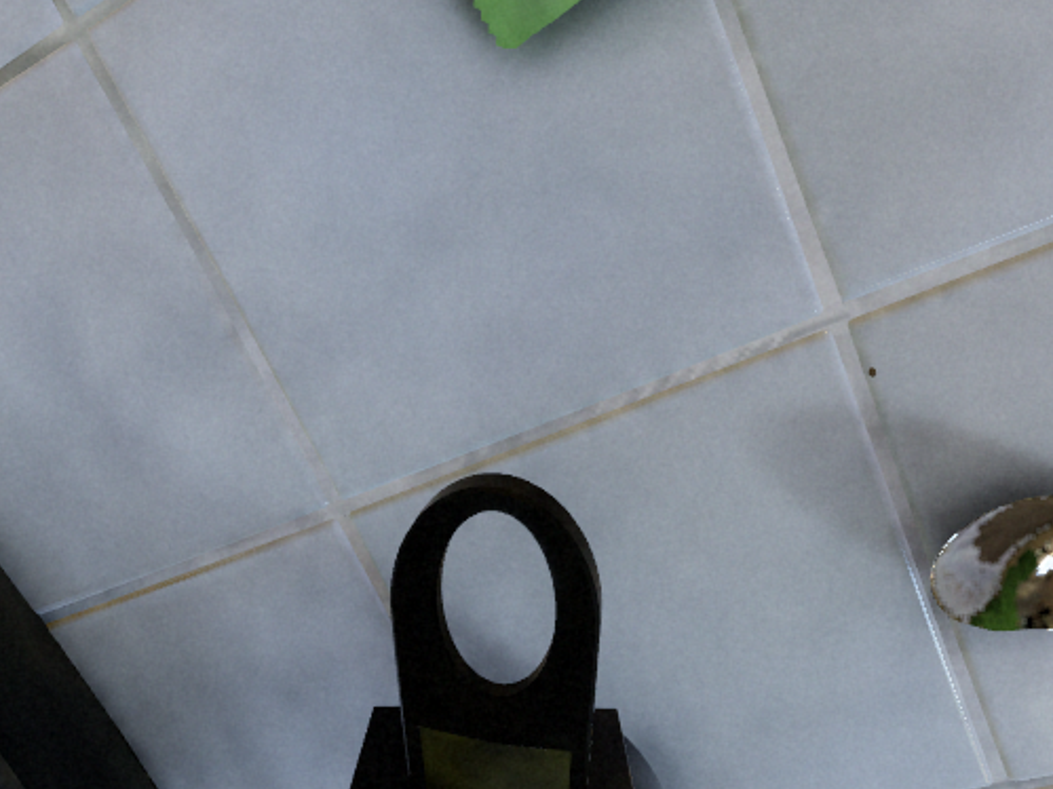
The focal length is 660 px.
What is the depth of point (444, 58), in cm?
12.0
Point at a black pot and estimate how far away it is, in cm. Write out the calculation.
Position in the image: (530, 730)
Opposite edges: (396, 674), (597, 674)
Span in the image = 597 - 396 = 201 px
Physical span ≈ 2.3 cm
Depth = focal length * physical span / span in the image = 660 * 2.3 / 201 = 7.6 cm
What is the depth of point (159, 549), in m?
0.161
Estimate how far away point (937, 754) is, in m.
0.142
